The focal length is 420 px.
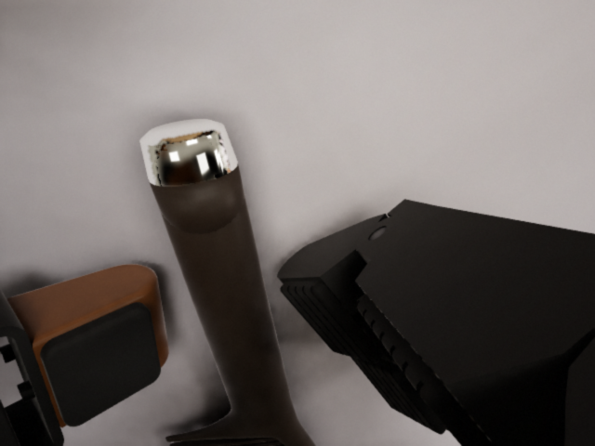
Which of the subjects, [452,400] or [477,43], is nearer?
[452,400]

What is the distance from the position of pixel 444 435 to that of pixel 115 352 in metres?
0.143

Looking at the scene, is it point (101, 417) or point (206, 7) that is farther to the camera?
point (101, 417)

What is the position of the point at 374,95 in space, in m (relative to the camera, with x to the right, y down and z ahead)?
(0.017, -0.028, 0.094)

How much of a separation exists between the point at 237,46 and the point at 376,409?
134 mm

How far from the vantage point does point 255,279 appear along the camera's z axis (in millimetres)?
104

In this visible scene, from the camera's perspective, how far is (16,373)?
0.124 metres

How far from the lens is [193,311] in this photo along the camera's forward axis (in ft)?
0.395

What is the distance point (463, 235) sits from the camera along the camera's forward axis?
5.3cm

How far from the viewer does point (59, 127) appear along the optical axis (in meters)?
0.089

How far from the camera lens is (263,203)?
105mm

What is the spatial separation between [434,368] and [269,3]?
2.88 inches

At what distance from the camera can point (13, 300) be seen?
89mm

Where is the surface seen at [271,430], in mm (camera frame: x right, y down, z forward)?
(-9, 68, 139)

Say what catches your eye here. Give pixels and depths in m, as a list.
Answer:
- dark brown comb [226, 297]: 0.103 m

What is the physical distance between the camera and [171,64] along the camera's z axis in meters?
0.085

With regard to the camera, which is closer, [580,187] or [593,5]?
[593,5]

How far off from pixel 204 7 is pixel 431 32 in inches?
1.84
